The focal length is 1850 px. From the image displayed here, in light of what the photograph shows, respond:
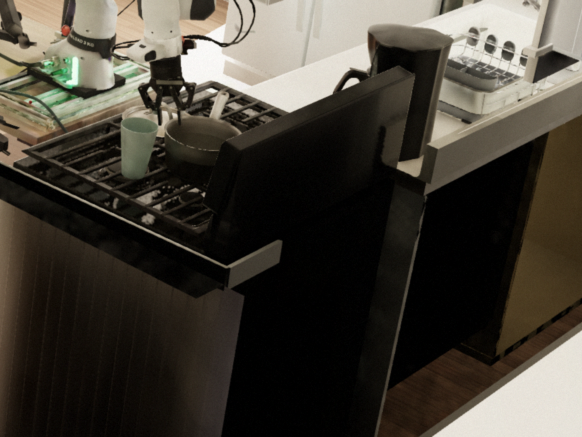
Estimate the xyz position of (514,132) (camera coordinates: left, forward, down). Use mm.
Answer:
(-605, 4998, -232)

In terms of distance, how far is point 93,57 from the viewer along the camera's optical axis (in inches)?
191.47

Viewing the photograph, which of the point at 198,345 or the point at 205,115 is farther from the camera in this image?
the point at 205,115

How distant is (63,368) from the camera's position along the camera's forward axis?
4428 millimetres

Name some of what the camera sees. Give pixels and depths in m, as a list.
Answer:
- light teal cup (140,151): 4.319 m

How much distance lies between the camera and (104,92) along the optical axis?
4942 millimetres

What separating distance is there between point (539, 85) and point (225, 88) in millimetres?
925

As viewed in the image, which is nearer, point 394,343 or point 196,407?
point 196,407

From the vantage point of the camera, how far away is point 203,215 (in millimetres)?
4270

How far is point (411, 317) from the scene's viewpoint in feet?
16.441

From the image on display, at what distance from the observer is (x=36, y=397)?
14.805ft

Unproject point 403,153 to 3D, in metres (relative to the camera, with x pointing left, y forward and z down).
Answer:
(-0.291, 4.774, -0.167)

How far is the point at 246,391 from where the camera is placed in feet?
14.702

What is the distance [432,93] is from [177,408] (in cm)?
110.0

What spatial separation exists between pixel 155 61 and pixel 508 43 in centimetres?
139.5

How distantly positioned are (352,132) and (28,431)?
3.574 ft

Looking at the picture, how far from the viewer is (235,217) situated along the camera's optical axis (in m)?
4.116

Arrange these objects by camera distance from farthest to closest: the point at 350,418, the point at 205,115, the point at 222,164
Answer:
the point at 350,418, the point at 205,115, the point at 222,164
